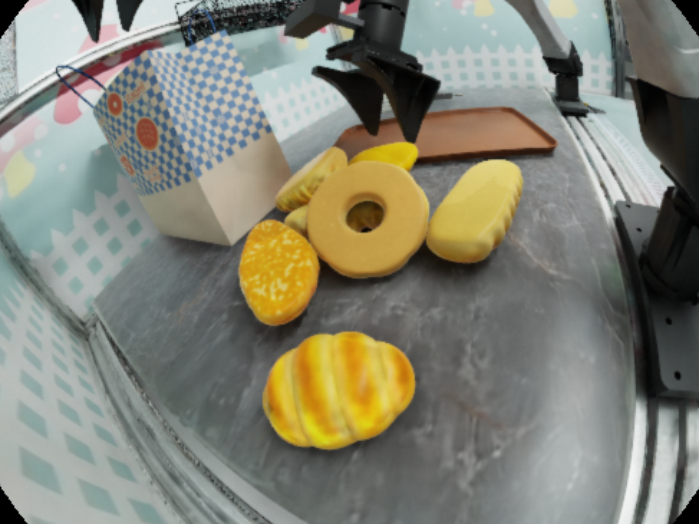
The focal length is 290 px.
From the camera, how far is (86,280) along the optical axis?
1.303 ft

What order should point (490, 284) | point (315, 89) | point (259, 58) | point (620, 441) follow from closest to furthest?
point (620, 441) → point (490, 284) → point (259, 58) → point (315, 89)

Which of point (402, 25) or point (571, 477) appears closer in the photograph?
point (571, 477)

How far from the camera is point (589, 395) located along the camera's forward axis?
0.110 meters

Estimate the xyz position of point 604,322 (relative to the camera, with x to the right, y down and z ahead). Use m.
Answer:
(0.174, 0.041, 0.137)

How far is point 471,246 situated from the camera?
0.619 feet

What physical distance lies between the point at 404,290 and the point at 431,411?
97mm

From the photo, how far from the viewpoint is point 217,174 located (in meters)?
0.323

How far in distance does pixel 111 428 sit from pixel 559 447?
417 millimetres

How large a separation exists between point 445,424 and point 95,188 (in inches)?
25.71

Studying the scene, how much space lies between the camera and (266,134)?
1.211 ft

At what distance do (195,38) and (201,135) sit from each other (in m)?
0.383

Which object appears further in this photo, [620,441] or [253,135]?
[253,135]

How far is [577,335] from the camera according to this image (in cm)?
14.0

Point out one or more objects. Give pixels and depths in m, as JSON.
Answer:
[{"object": "ring shaped donut", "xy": [359, 259], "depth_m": 0.225}, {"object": "striped oval fake bread", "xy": [340, 369], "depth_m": 0.136}, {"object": "black wire basket", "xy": [194, 38], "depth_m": 0.423}, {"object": "brown tray", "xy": [514, 137], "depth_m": 0.378}, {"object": "speckled orange fake bread", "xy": [287, 262], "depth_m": 0.220}, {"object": "ribbed yellow fake bread", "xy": [491, 201], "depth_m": 0.204}]

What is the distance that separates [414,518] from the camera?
97 millimetres

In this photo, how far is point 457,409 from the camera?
0.136 metres

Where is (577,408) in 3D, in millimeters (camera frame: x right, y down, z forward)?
(126, 81, 108)
